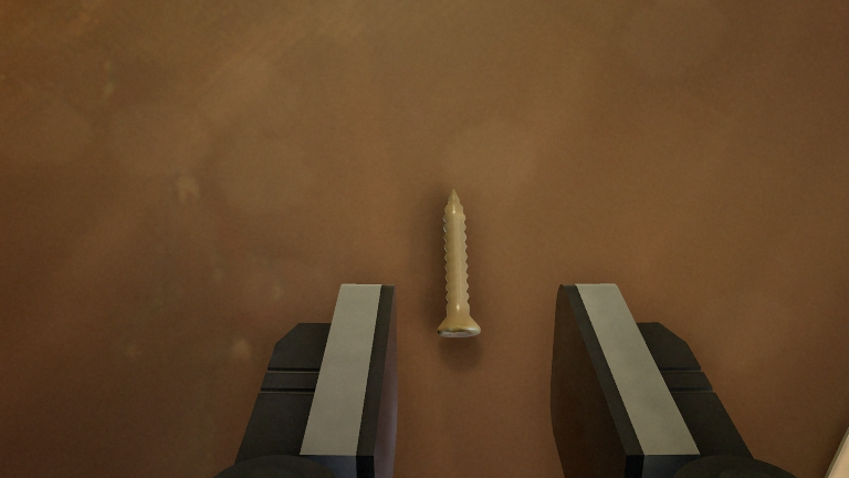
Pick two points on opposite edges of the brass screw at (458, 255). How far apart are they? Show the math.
Real span ≈ 2.4 cm
Opposite edges: (458, 196), (458, 337)
Span in the image = 337 - 196 = 141 px
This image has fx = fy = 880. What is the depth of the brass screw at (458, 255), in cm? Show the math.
Distance = focal length * real span / span in the image = 880 * 2.4 / 141 = 15.0 cm
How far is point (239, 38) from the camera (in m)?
0.157
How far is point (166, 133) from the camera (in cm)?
15.4
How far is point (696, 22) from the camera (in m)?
0.158
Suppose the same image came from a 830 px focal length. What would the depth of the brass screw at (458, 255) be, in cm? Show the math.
Distance = focal length * real span / span in the image = 830 * 2.4 / 141 = 14.1 cm
